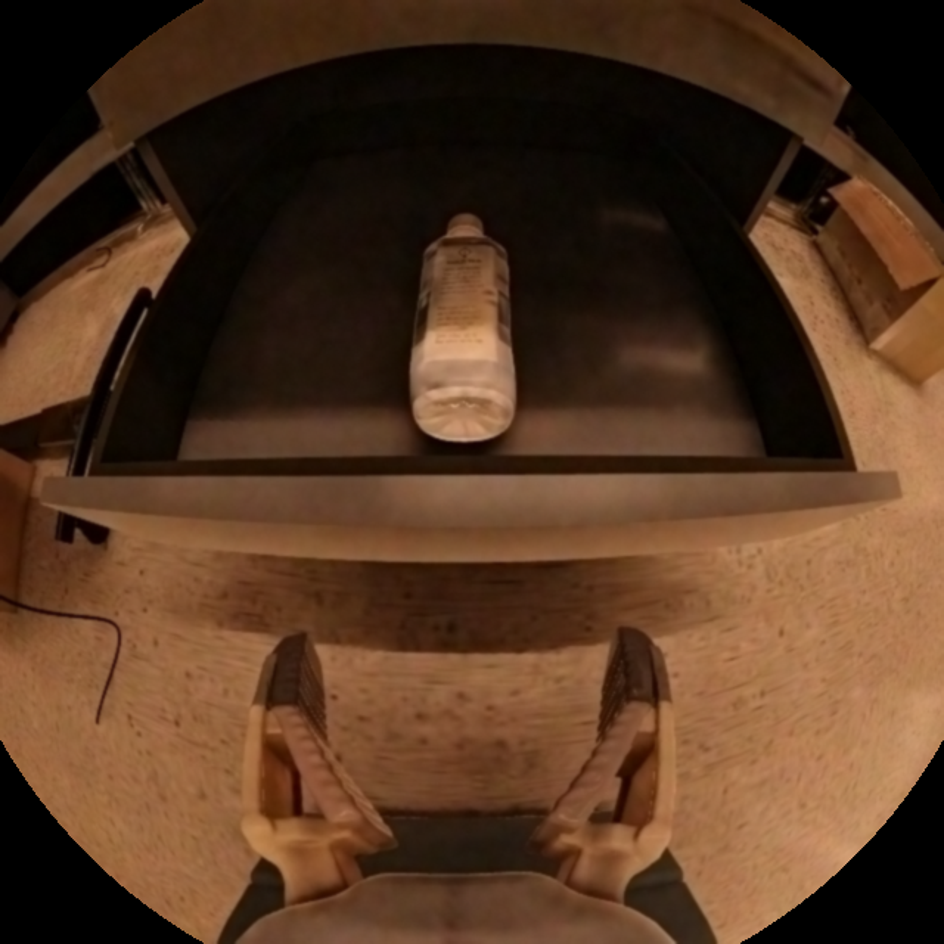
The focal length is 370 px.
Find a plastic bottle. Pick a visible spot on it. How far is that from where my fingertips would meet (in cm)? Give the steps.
Where the fingertips would meet: at (461, 639), depth ~ 14.1 cm
Plastic bottle: at (462, 384), depth ~ 18.7 cm
Forward = object depth - fingertip depth = 18.7 - 14.1 = 4.6 cm
Right of the fingertips ~ -0.1 cm
Down from the fingertips ~ -11.3 cm
Straight-line distance = sqrt(forward**2 + right**2 + down**2) = sqrt(4.6**2 + (-0.1)**2 + (-11.3)**2) = 12.2 cm
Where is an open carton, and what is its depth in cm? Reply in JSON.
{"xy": [826, 245], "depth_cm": 62.1}
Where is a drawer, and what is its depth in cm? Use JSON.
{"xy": [671, 453], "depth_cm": 24.4}
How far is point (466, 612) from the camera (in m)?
0.375
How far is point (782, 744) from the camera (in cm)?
29.4
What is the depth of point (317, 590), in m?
0.380
